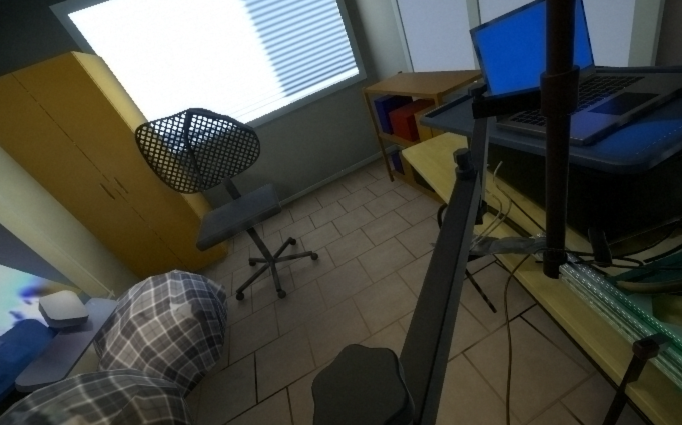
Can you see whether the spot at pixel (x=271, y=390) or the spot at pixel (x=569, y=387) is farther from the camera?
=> The spot at pixel (x=271, y=390), it's more distant.
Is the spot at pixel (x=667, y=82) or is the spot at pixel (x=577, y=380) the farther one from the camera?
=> The spot at pixel (x=577, y=380) is further away.
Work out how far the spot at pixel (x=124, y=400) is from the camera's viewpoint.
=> Close to 100.6cm.
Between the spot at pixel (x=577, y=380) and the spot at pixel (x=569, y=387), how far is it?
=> Best guess: 4.1cm.
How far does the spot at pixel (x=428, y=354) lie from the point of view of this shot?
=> Somewhere near 15.0cm.
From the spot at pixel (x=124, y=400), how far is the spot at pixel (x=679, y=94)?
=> Looks like 168.3cm.
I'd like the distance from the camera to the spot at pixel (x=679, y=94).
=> Close to 50.9cm.
